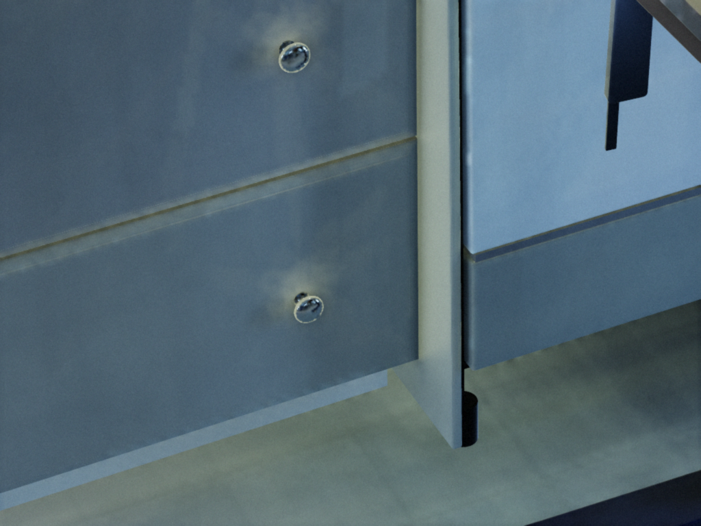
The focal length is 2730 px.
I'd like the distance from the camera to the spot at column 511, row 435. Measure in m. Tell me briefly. It's about 2.93 m away.
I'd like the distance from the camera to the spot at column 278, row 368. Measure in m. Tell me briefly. It's about 2.78 m away.
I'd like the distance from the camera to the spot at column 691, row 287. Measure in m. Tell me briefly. It's about 2.85 m away.
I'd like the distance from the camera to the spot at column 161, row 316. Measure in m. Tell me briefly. It's about 2.67 m away.
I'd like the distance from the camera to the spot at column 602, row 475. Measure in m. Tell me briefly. It's about 2.88 m away.
